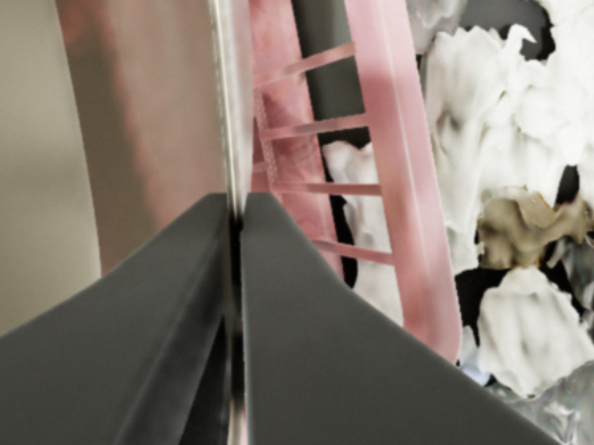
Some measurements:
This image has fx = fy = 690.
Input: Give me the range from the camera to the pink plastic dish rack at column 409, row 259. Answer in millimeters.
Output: 233 millimeters
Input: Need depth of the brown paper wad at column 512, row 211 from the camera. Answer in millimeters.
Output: 347 millimeters
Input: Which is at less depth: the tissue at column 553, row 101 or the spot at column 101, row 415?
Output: the spot at column 101, row 415
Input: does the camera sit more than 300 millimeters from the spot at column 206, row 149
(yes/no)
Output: no
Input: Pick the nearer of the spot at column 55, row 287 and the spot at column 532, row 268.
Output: the spot at column 55, row 287
